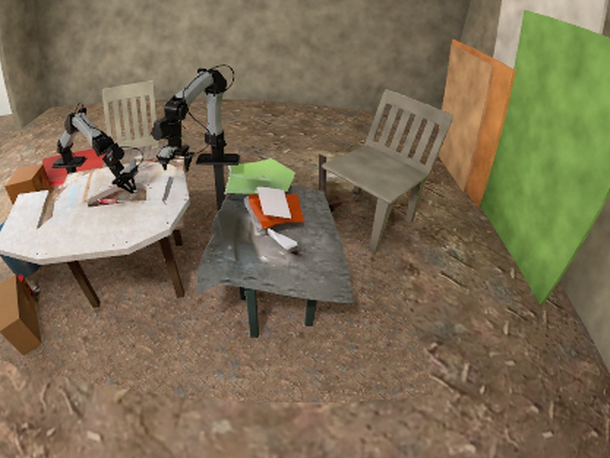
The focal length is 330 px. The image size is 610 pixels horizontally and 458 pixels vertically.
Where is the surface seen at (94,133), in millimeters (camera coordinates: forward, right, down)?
(1185, -893, -405)

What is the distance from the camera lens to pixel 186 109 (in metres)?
1.153

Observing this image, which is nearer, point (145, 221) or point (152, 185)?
point (145, 221)

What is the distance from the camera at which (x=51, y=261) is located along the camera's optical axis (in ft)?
3.271

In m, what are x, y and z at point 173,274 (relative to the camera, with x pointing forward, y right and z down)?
(1.442, -0.605, 0.202)

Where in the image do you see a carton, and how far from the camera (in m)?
(22, 306), 1.163 m

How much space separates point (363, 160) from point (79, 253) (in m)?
1.640

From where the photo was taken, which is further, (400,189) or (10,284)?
(400,189)

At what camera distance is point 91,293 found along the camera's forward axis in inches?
53.64

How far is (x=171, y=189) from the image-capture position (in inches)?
52.48

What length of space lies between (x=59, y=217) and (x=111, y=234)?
332 millimetres

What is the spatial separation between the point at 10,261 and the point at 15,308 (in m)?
0.456

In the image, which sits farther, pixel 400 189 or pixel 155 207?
pixel 400 189

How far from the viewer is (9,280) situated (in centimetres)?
119.5

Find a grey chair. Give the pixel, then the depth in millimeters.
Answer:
(391,174), 1929 millimeters

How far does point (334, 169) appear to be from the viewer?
6.276 ft

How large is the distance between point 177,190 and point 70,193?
1.781 ft

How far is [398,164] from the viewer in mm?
2046

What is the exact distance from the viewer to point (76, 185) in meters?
1.320
